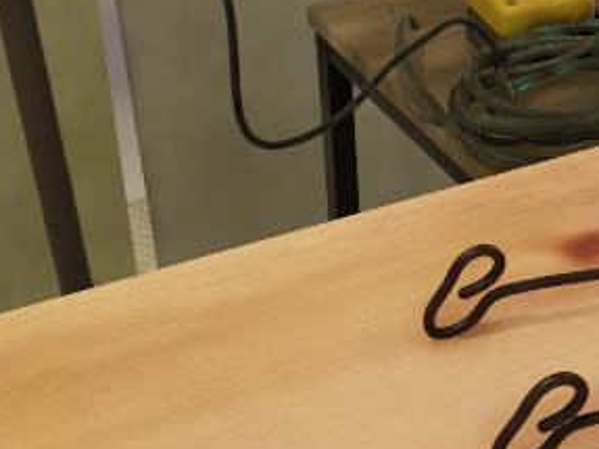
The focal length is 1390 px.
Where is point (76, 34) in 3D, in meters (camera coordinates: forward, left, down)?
(1.188, 0.186, -0.159)

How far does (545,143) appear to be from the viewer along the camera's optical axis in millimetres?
887

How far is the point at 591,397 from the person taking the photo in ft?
1.489

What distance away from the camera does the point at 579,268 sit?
0.517 metres

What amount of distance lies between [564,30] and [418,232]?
1.555 feet

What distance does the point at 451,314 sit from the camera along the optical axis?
49.9cm

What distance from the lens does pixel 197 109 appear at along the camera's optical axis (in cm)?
130.8

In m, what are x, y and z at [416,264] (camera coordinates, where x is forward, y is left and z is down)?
(0.528, -0.045, 0.015)

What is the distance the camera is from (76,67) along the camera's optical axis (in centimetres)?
120.0

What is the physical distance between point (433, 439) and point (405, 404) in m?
0.020

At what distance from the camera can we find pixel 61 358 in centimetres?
49.5

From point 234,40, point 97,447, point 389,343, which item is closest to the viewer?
point 97,447

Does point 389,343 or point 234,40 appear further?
point 234,40

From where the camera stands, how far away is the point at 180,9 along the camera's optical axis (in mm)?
1252

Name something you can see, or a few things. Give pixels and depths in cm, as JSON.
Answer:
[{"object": "black wire rack", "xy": [570, 416], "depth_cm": 41.6}]

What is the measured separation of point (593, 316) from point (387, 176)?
3.057 feet

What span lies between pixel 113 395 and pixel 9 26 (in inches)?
9.21
